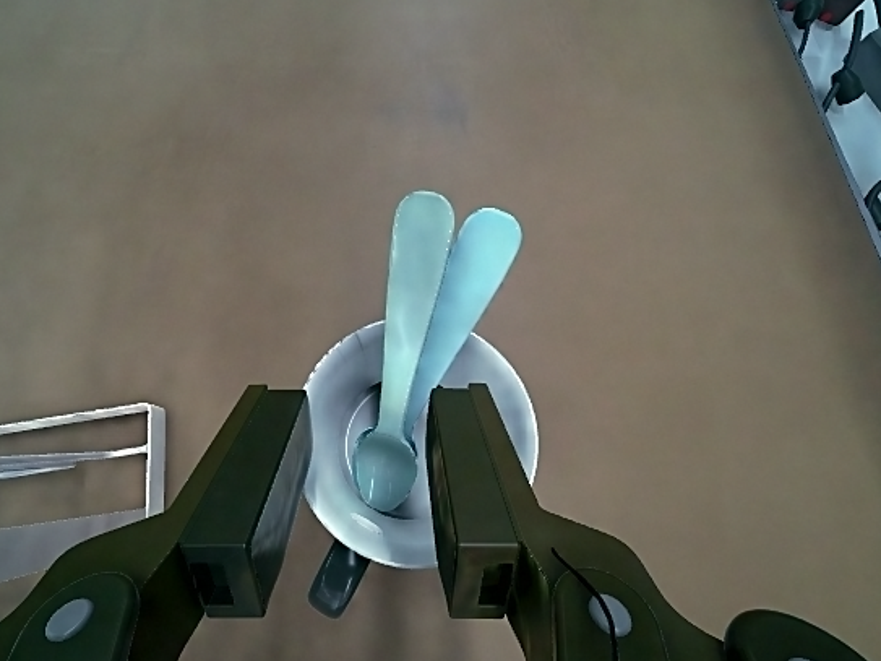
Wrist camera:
The separation between the fingertips and the spoon near <408, 278> measures 5.9 cm.
The forward offset of the blue spoon near <466, 298> from the gripper's fingertips along the approach axis is 5.1 cm.
The forward offset of pixel <563, 236> from the gripper's fingertips along the approach axis is 19.2 cm.
